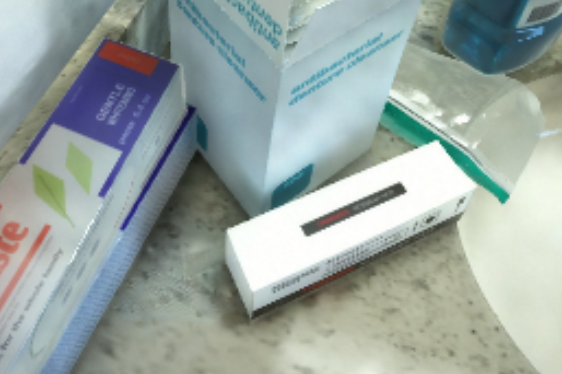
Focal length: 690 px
Input: How much length does the small white box located at <278, 237> have, in meters? No need to be exact. Leave out the unit.
Output: 0.16
